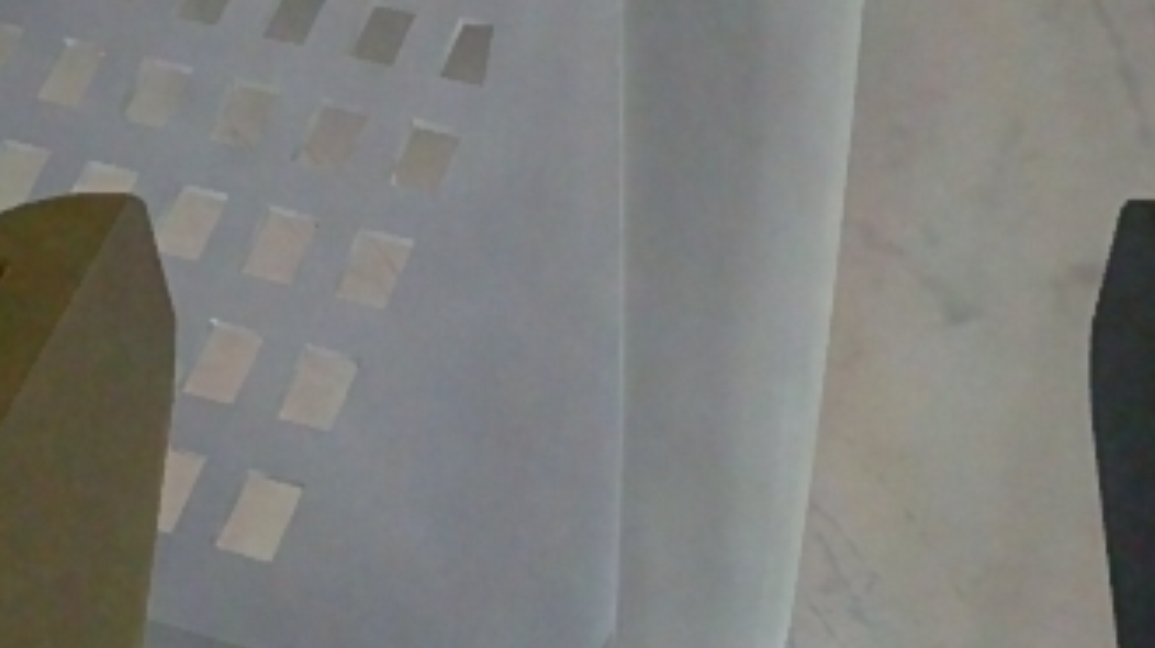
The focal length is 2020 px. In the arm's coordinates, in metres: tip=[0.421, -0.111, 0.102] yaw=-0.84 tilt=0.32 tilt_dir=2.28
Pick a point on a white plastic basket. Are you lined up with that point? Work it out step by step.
White plastic basket: pixel (701, 68)
Going straight down, the gripper lands at: (717, 68)
Gap right in the picture ≈ -0.001 m
Gap up in the picture ≈ -0.001 m
Picture right, in the arm's axes = (cos(yaw), sin(yaw)) = (cos(-0.84), sin(-0.84)) = (0.667, -0.745)
Picture up, in the arm's axes = (-sin(yaw), cos(yaw)) = (0.745, 0.667)
Move = gap right · picture right + gap up · picture up = -0.001 · (0.667, -0.745) + (-0.001) · (0.745, 0.667) = (-0.001, 0.000) m
Target = tip + move = (0.421, -0.111) + (-0.001, 0.000) = (0.420, -0.111) m
Length of the move = √((-0.001)² + 0.000²) = 0.001 m
Lined up (within 0.02 m)? 0.001 < 0.02, so yes
